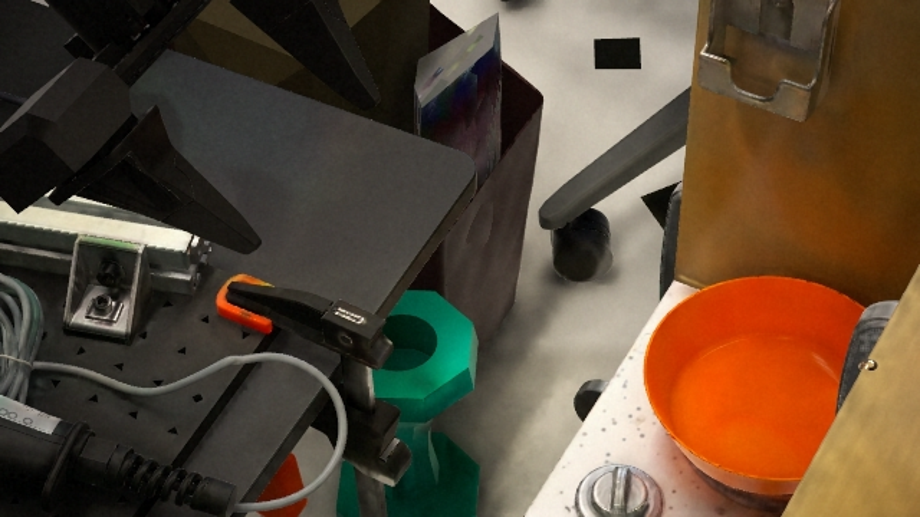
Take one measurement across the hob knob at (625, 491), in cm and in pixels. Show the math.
Real size ≈ 3.4 cm
Opposite edges: (591, 491), (648, 491)
Apparent size = 648 - 591 = 57 px
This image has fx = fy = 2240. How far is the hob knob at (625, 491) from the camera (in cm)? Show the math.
Depth = focal length × real size / apparent size = 2240 × 3.4 / 57 = 133.6 cm
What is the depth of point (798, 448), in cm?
135.6
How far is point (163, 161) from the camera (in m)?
0.84
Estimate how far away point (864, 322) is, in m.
0.97
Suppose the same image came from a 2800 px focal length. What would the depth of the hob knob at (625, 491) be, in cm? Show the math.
Depth = focal length × real size / apparent size = 2800 × 3.4 / 57 = 167.0 cm
